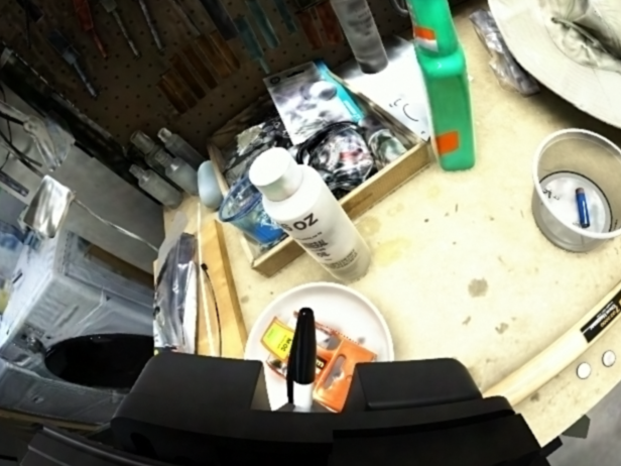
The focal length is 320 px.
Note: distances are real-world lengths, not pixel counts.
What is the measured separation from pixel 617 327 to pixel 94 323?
3.493 feet

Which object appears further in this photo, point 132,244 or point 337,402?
point 132,244

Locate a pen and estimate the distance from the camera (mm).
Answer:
(306, 394), 120 mm

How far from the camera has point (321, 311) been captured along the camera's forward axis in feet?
1.02

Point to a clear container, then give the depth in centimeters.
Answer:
[587,158], 23.6 centimeters

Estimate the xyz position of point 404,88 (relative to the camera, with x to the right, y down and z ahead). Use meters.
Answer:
(0.132, -0.203, 0.399)

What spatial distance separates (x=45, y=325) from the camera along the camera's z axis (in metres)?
0.66

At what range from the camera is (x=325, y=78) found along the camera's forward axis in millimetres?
458

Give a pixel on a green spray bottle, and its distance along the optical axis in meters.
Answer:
(436, 81), 0.239 meters

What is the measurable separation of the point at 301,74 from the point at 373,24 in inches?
5.46

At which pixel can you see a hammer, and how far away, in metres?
(552, 356), 0.193 metres

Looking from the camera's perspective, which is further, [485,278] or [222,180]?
[222,180]

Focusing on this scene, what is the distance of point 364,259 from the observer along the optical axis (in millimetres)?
311

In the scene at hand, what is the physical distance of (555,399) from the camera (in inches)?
7.43

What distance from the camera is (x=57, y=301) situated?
629 millimetres

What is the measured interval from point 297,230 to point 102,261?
0.67m

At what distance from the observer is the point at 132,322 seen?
0.79 meters

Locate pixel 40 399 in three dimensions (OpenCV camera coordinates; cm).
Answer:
(-142.6, 88.2, 106.7)

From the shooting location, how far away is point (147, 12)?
1.072ft

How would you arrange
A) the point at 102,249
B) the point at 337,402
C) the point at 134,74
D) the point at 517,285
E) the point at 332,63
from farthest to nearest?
the point at 102,249 > the point at 332,63 > the point at 134,74 > the point at 517,285 > the point at 337,402

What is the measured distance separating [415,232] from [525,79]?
26.9cm
